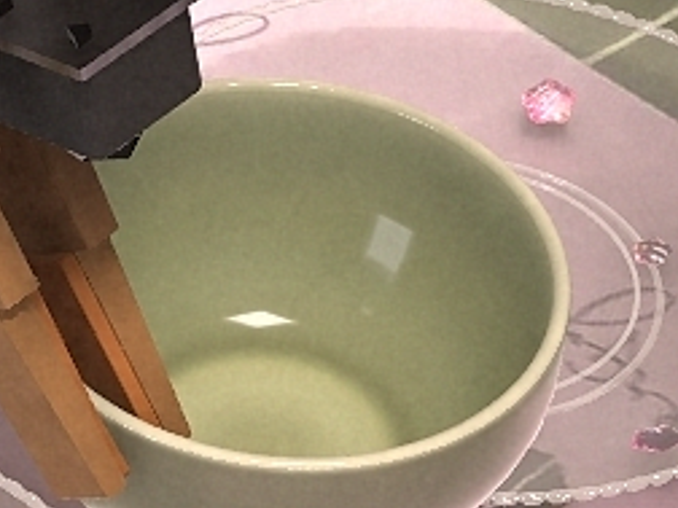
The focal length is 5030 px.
(1) I'd like the distance from the camera to the spot at pixel x=240, y=210. I need it in centimeters.
Solution: 85.0
(2) What's farther from the viewpoint: the spot at pixel x=308, y=114 or the spot at pixel x=111, y=17?
Solution: spot at pixel x=308, y=114
(3) Please compute the straight-line distance between the spot at pixel x=240, y=210 and the spot at pixel x=71, y=254. I need it in centimeters.
Solution: 8.1
(4) Work out how far the spot at pixel x=466, y=482 is from the camera's viewpoint. I need it in centimeters.
Solution: 78.9
(5) Estimate how far from the lens the spot at pixel x=243, y=315 is. I need it in centimeters.
Solution: 85.2
(6) Camera distance of the spot at pixel x=71, y=254? I need it in centimeters.
Solution: 77.3
